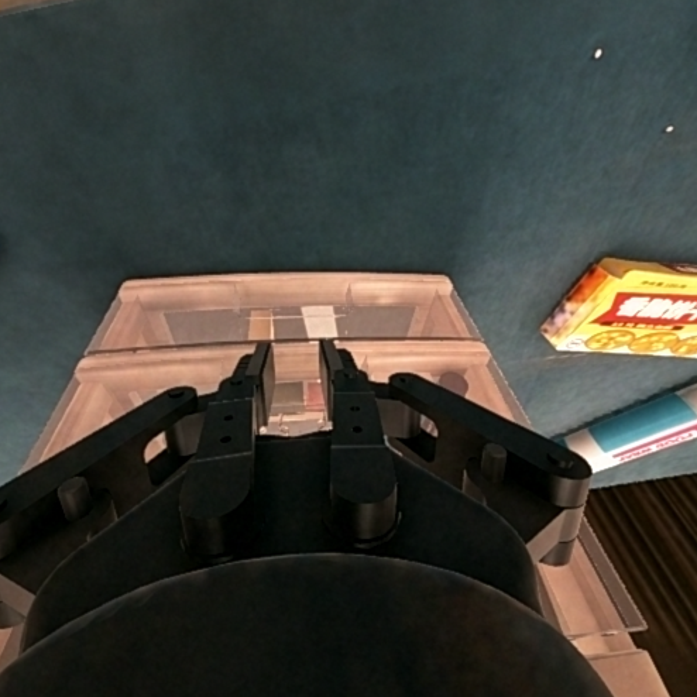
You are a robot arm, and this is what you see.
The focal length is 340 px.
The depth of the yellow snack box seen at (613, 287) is 23.1cm.
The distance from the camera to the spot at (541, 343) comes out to 30.3cm.
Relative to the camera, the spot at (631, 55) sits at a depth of 14.9cm.
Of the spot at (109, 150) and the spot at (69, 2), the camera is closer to the spot at (69, 2).
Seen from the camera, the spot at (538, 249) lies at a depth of 22.5cm.
